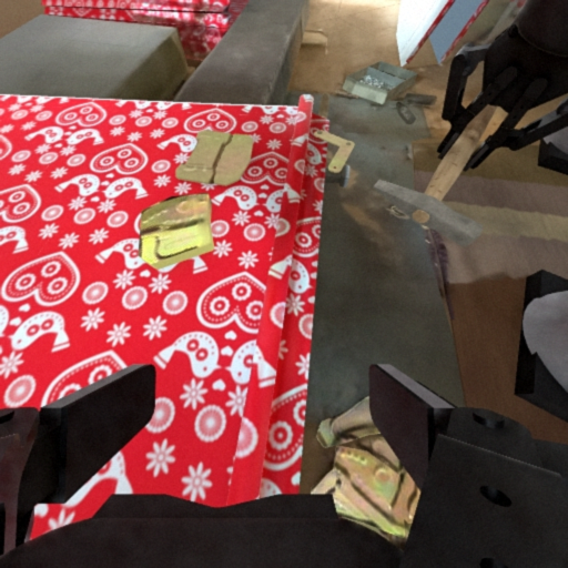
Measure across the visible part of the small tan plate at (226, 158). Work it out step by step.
Actual span ≈ 6.3 cm
Edge pixels: (190, 154), (249, 162)
Span in pixels = √((249 - 190)² + (162 - 154)²) = 60 px
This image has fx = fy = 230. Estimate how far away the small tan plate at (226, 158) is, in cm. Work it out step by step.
Depth = focal length × actual span / span in pixels = 230 × 6.3 / 60 = 24.1 cm
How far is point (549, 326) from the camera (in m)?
0.242
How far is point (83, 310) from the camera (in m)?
0.182
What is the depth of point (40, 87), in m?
0.356
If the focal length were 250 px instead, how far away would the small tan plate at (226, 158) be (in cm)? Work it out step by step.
Depth = focal length × actual span / span in pixels = 250 × 6.3 / 60 = 26.2 cm
